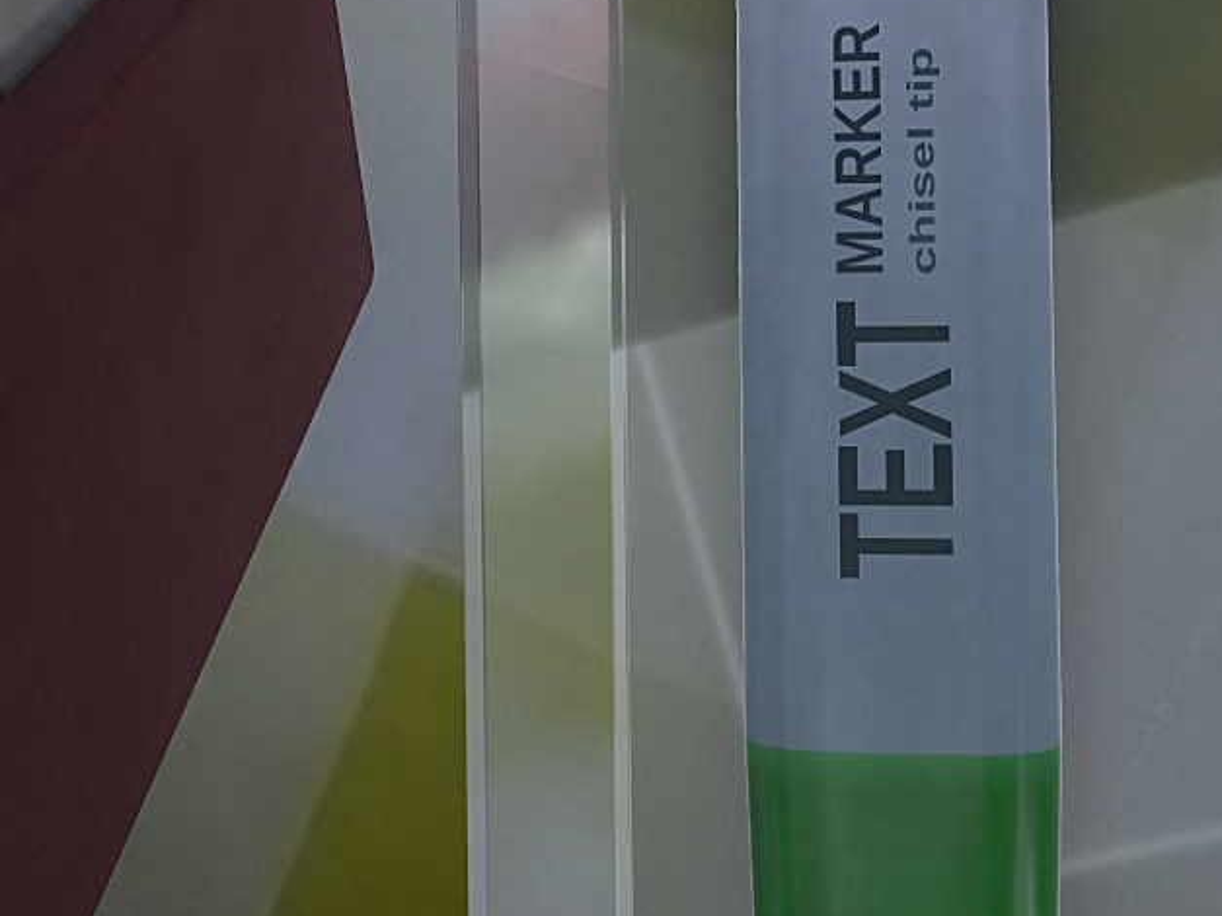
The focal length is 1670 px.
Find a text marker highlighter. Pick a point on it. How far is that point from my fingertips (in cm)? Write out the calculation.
Where the fingertips would meet: at (805, 82), depth ≈ 7.5 cm
Text marker highlighter: at (936, 745), depth ≈ 13.2 cm
Forward = object depth - fingertip depth = 13.2 - 7.5 = 5.7 cm
Right of the fingertips ≈ 1.2 cm
Down from the fingertips ≈ 4.8 cm
Distance = √(forward² + right² + down²) = √(5.7² + 1.2² + 4.8²) = 7.5 cm
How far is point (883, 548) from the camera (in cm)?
13.2
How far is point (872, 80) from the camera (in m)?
0.132
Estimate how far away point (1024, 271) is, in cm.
13.1
